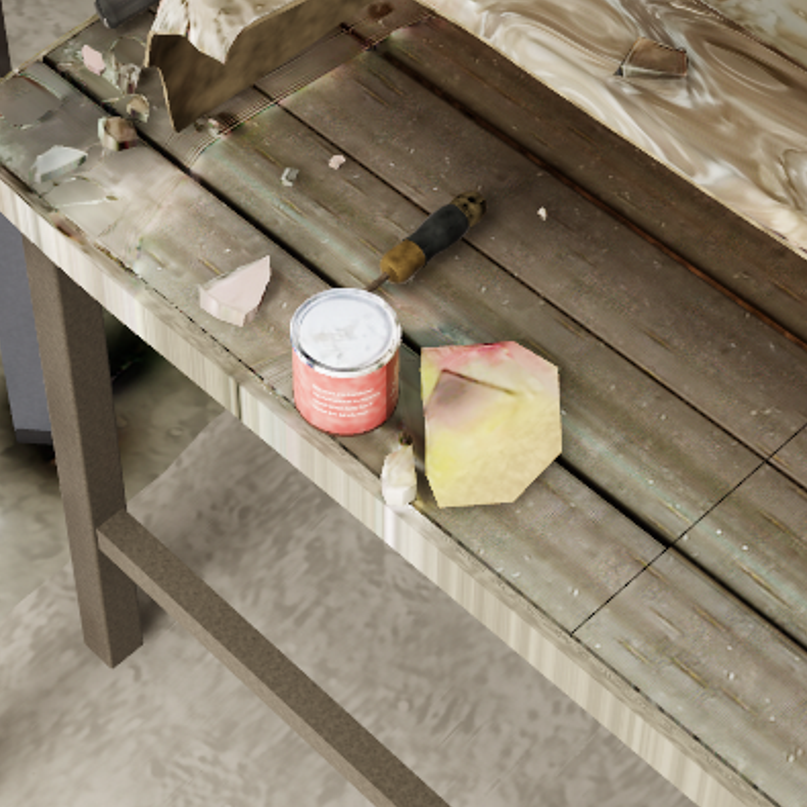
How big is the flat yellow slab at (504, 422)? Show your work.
Real size ≈ 8.7 cm
Endpoints: (425, 428), (559, 418)
Size in the image = √((559 − 425)² + (428 − 418)²) = 134 px
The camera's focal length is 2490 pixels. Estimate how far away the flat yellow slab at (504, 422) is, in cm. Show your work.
Distance from the camera = focal length × real size / size in the image = 2490 × 8.7 / 134 = 161.7 cm
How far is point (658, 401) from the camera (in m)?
1.621
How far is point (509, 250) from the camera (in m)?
1.722
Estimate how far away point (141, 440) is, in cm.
254.9
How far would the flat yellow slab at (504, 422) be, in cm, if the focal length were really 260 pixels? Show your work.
Distance from the camera = focal length × real size / size in the image = 260 × 8.7 / 134 = 16.9 cm
